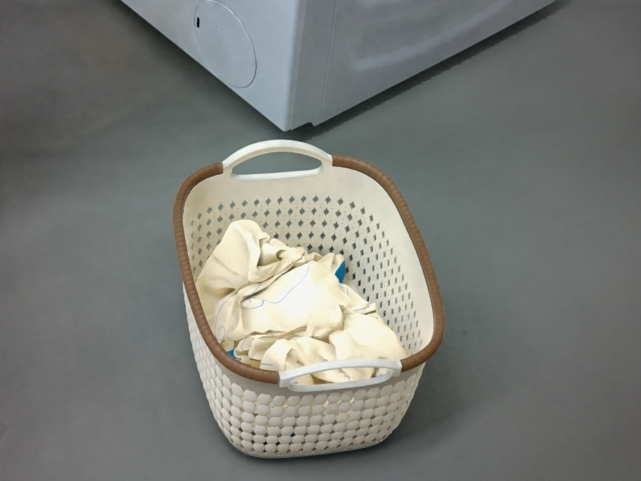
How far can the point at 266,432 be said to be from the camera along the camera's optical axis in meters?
1.533

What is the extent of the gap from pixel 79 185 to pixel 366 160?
334 mm

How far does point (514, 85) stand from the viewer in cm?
204.4

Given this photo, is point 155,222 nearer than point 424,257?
No

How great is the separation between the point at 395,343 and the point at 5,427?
382mm

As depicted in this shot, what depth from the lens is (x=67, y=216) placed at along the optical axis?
1.792m

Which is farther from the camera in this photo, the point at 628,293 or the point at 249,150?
the point at 628,293

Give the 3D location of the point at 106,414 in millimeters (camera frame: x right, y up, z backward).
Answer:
(-209, -170, -1602)

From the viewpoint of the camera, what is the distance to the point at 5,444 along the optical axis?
5.128ft

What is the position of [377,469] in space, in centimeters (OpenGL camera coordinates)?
(5.5, -22.1, -159.1)

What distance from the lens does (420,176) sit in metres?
1.902

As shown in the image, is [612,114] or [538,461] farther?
[612,114]

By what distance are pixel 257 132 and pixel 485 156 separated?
10.63 inches

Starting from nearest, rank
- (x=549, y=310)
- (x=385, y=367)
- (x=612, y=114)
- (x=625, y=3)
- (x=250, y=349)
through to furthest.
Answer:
(x=385, y=367) < (x=250, y=349) < (x=549, y=310) < (x=612, y=114) < (x=625, y=3)

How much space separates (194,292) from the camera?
1516mm

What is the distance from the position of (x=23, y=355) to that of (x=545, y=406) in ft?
1.736

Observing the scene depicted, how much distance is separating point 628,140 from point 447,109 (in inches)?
8.77

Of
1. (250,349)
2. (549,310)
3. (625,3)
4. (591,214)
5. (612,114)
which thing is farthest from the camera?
(625,3)

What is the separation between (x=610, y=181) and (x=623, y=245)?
0.351 ft

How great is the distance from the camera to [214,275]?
5.414 feet

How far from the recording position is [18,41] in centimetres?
199.9

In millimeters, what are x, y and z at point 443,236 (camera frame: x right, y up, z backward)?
(137, 5, -1835)

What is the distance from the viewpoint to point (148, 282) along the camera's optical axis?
5.690 feet
